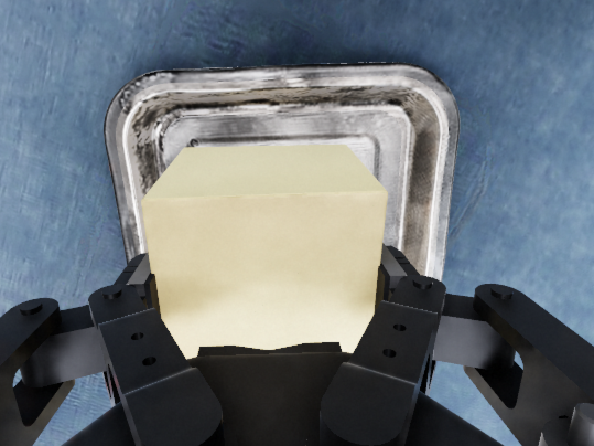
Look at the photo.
distance to the surface at x=430, y=265 minus distance to the surface at x=196, y=201 - 5.3 inches
farthest of the surface at x=543, y=194 and the surface at x=166, y=333 - The surface at x=543, y=194
3D distance between the surface at x=304, y=62 and the surface at x=196, y=201 - 5.5 inches
the surface at x=150, y=248 or the surface at x=306, y=46 farther away - The surface at x=306, y=46
